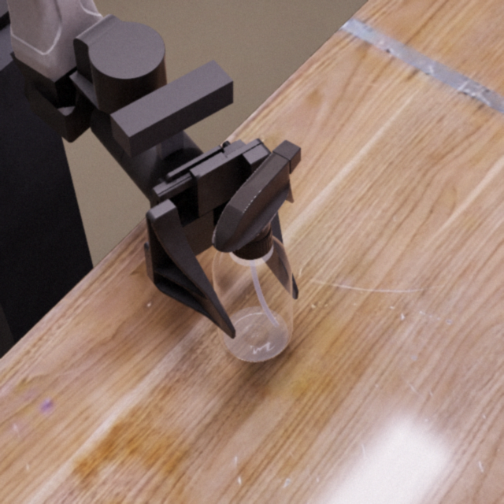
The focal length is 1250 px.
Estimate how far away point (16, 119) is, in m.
1.270
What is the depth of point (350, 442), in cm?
96.2
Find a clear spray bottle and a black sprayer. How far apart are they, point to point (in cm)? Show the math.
Clear spray bottle: pixel (265, 311), depth ≈ 93.4 cm
Black sprayer: pixel (255, 209), depth ≈ 86.9 cm
Offset in the image plane ≈ 7.5 cm
Depth offset = 93.4 - 86.9 = 6.5 cm
Straight-line distance = √(offset in the image plane² + depth offset²) = √(7.5² + 6.5²) = 9.9 cm
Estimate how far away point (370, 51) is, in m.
1.205
